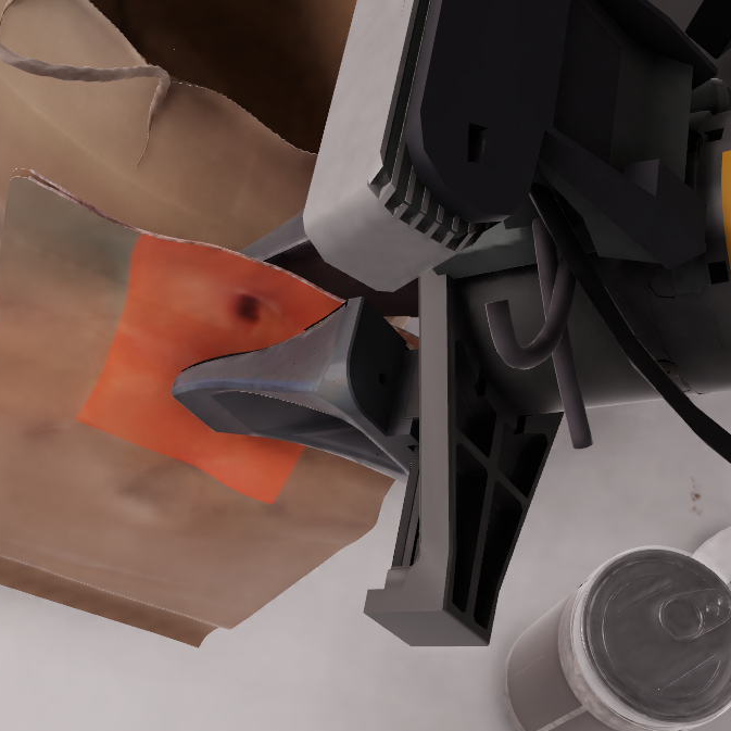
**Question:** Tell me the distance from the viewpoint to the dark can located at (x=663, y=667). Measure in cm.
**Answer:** 50.2

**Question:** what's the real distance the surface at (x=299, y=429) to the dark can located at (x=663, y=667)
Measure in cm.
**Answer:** 25.4

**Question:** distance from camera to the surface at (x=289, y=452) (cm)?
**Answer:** 34.7

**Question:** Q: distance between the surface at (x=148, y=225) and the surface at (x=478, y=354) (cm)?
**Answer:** 22.9

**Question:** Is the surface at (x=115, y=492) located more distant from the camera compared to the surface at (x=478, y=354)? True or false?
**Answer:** True

